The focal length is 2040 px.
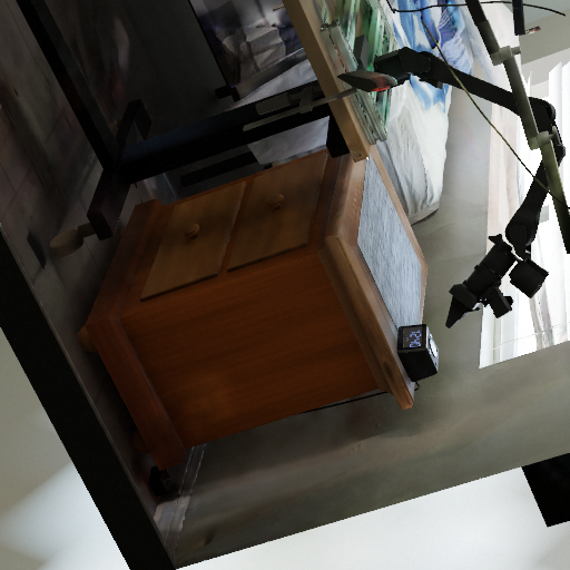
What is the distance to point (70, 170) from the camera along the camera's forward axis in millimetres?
4661

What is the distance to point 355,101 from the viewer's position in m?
4.171

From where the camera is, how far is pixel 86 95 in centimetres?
448.1

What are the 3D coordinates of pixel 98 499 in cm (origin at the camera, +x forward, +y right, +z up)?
(418.5, -38.3, -44.0)

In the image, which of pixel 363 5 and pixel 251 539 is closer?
pixel 251 539

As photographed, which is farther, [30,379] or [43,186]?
[43,186]

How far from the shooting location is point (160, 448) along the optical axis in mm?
4441

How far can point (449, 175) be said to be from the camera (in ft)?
18.213

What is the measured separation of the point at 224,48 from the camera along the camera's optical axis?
15.919ft

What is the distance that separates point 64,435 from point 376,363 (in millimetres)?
677

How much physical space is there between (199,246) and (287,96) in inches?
18.39

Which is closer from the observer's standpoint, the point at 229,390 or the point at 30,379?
the point at 30,379

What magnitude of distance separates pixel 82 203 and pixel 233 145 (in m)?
0.421

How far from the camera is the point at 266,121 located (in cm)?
413.0

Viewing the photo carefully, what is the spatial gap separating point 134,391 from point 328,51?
85.4 centimetres

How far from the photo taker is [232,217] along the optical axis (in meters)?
4.553

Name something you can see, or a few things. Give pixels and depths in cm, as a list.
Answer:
- wooden furniture (198,252): 445.2 cm
- grey placemat (403,283): 455.2 cm
- black alarm clock (414,352): 427.7 cm

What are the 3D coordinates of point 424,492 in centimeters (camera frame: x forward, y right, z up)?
(410.7, 28.1, -41.8)
